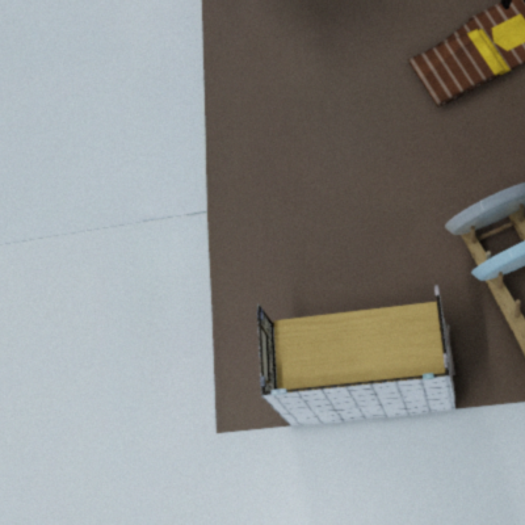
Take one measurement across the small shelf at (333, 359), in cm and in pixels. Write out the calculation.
True size ≈ 32.7 cm
Edge pixels: (259, 367), (449, 347)
Apparent size = √((449 − 259)² + (367 − 347)²) = 191 px
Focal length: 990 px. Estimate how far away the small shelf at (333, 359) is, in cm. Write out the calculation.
Distance = focal length × true size / apparent size = 990 × 32.7 / 191 = 169.5 cm
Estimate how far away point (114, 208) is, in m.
2.125
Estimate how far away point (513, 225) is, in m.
1.908
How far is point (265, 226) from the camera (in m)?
2.031
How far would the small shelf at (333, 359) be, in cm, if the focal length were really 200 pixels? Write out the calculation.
Distance = focal length × true size / apparent size = 200 × 32.7 / 191 = 34.2 cm
